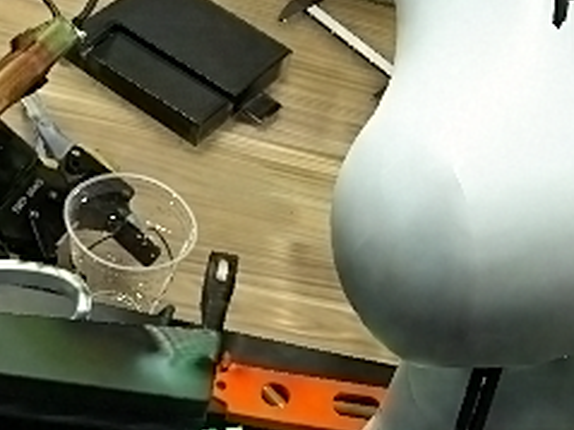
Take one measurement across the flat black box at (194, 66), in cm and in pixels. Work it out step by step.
True size ≈ 17.9 cm
Edge pixels: (105, 6), (268, 115)
Apparent size = √((268 - 105)² + (115 - 6)²) = 196 px
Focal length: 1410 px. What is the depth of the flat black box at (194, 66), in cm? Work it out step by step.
Depth = focal length × true size / apparent size = 1410 × 17.9 / 196 = 128.8 cm
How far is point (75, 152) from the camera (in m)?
1.078
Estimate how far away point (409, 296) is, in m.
0.491
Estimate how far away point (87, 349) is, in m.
0.761
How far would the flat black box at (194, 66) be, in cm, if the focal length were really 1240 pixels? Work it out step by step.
Depth = focal length × true size / apparent size = 1240 × 17.9 / 196 = 113.2 cm
